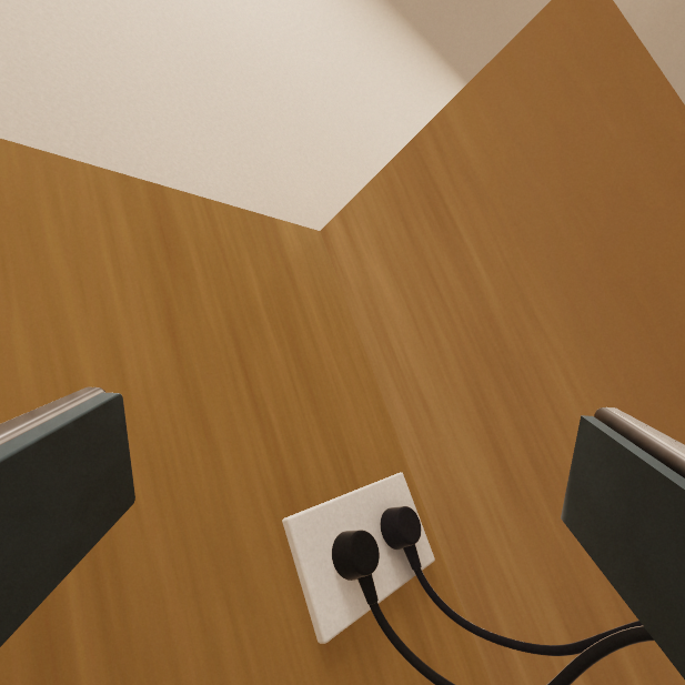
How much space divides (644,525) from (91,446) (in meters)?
0.079

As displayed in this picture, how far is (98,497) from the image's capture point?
0.064 m

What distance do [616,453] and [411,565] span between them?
0.324 m

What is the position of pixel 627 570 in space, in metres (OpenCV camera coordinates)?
(0.039, 0.031, 0.053)

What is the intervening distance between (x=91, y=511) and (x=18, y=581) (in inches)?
0.56

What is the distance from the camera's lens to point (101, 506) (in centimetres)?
6.5

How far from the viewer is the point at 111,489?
6.8cm

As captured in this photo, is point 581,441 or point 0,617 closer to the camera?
point 0,617

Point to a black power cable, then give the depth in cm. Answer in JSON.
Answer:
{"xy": [400, 529], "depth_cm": 32.8}

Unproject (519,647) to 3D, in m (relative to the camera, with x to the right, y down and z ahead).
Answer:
(0.126, 0.217, 0.273)

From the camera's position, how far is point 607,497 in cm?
5.9

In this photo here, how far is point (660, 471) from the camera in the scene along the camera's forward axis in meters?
0.049

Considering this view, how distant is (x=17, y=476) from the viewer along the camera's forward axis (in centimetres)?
4.9

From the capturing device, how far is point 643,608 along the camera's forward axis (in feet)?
0.163

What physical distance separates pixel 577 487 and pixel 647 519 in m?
0.017

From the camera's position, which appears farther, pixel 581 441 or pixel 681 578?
pixel 581 441

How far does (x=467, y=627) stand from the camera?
11.71 inches
